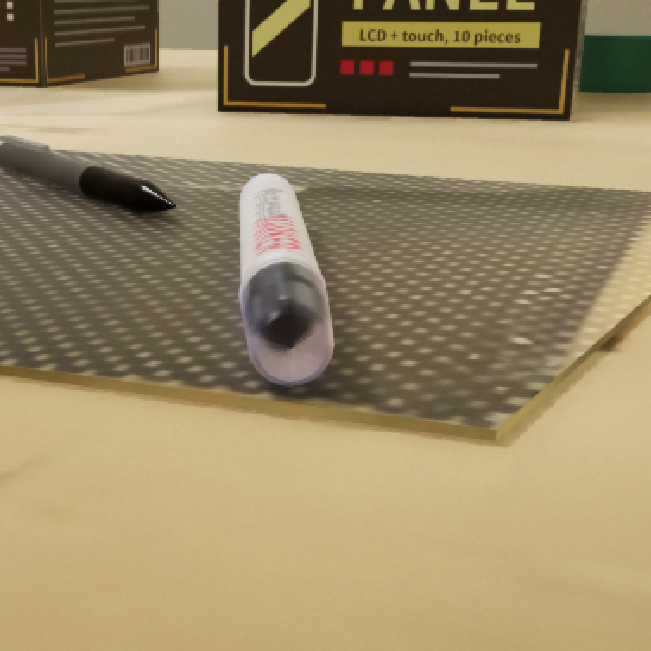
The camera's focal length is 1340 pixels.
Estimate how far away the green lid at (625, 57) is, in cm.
74.7
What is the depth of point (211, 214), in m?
0.380
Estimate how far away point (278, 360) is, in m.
0.213
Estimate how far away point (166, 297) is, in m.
0.282
